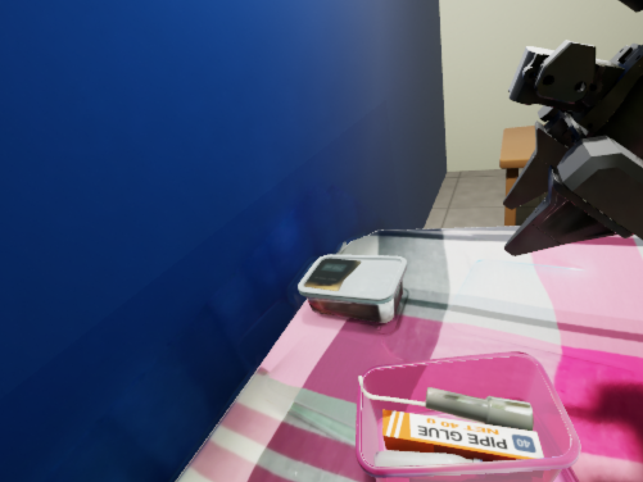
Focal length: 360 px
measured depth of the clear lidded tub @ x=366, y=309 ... 55 cm
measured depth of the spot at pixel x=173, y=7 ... 43 cm
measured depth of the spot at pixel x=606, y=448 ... 34 cm
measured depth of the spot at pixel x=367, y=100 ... 98 cm
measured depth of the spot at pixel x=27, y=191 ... 31 cm
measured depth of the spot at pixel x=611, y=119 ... 23 cm
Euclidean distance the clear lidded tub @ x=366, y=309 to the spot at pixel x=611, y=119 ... 38 cm
